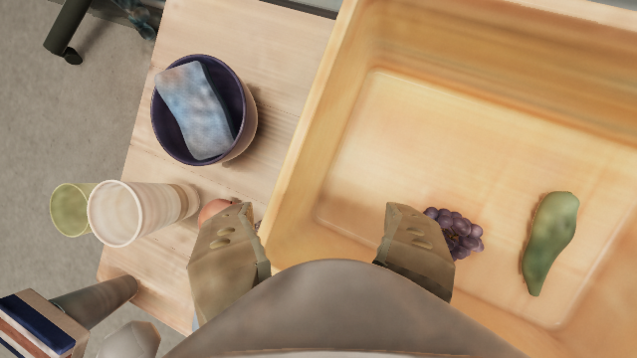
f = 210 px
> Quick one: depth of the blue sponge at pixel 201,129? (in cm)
28.4 centimeters.
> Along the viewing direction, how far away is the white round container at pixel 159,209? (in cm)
28.6 centimeters.
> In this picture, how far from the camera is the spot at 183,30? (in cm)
35.9 centimeters.
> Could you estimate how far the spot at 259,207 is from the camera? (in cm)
34.9 centimeters.
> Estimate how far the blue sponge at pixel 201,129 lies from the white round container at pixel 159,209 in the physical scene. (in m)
0.123 meters.
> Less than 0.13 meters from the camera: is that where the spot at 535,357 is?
No.
